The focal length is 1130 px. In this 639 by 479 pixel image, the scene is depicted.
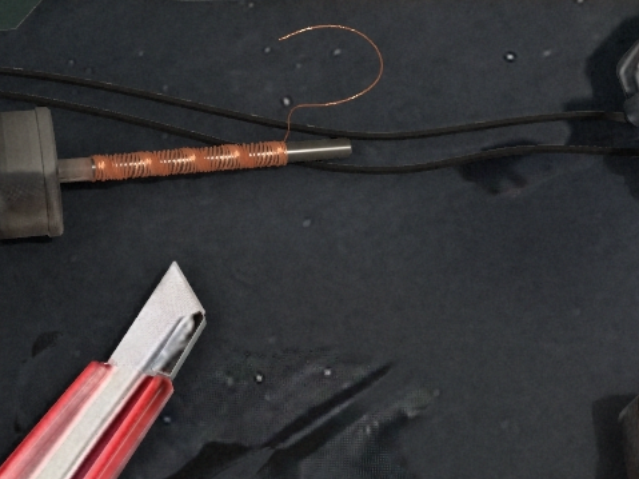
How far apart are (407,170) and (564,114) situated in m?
0.066

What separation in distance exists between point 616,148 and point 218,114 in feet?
0.495

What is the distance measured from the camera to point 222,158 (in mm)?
405

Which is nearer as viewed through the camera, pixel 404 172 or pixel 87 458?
pixel 87 458

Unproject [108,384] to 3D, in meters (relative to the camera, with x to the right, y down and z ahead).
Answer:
(-0.069, 0.048, 0.374)

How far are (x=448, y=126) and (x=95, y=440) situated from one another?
17.3 cm

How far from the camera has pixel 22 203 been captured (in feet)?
1.224

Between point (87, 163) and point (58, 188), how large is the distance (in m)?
0.022

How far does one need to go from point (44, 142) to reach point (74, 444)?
99mm

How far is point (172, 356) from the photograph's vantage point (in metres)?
0.378

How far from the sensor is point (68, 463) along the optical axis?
0.363m

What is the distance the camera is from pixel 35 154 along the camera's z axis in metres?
0.372

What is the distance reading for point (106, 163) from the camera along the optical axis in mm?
394

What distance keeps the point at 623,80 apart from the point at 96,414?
223 mm

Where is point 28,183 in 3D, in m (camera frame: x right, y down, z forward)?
(-0.094, -0.018, 0.371)

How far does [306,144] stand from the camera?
0.414 meters

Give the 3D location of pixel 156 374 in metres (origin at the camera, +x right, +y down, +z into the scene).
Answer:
(-0.054, 0.045, 0.377)

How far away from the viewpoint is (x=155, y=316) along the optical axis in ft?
1.261

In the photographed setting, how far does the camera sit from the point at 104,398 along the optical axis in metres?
0.372
